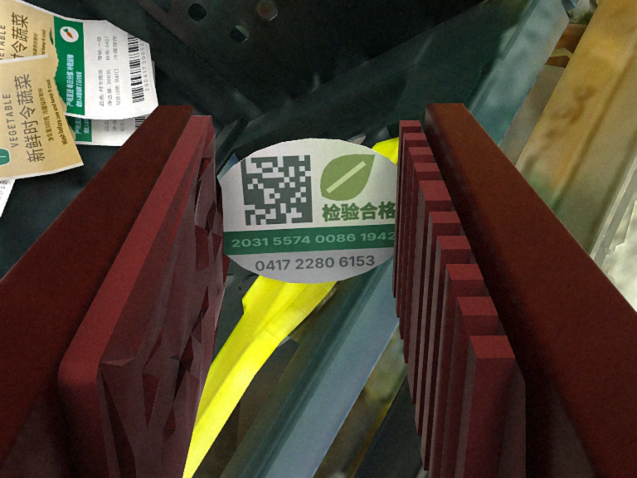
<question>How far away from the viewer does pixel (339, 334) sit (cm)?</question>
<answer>Its depth is about 17.1 cm.</answer>
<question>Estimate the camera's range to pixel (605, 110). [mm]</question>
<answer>349 mm or so.</answer>
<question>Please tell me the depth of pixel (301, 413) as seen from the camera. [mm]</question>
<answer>Somewhere near 164 mm.</answer>
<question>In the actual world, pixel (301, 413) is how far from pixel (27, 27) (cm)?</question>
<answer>Roughly 32.8 cm in a straight line.</answer>
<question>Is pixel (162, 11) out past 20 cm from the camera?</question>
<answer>Yes</answer>
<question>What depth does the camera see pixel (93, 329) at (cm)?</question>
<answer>Looks like 3.9 cm.</answer>
